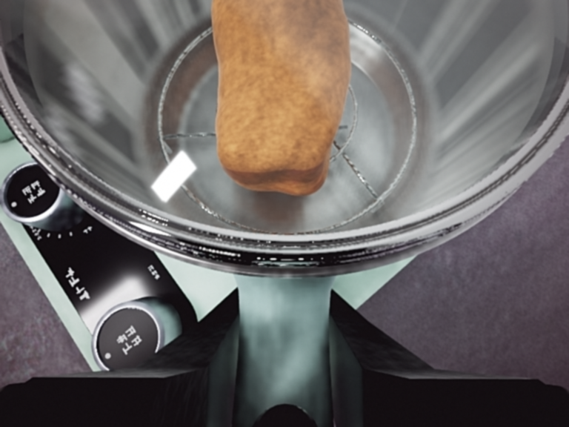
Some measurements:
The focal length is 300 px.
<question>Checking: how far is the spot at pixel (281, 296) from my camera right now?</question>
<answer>8.1 centimeters from the camera.</answer>
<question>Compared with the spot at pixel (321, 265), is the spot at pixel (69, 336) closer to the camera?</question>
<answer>No</answer>
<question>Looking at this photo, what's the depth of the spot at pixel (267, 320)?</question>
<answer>It's about 8.0 centimeters away.</answer>
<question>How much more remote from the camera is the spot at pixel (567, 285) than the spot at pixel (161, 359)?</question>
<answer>Around 13.6 centimeters, I think.</answer>
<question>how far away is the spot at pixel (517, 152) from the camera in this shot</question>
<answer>It's roughly 6.5 centimeters from the lens.</answer>
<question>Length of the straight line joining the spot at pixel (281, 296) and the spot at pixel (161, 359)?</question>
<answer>Roughly 3.3 centimeters in a straight line.</answer>
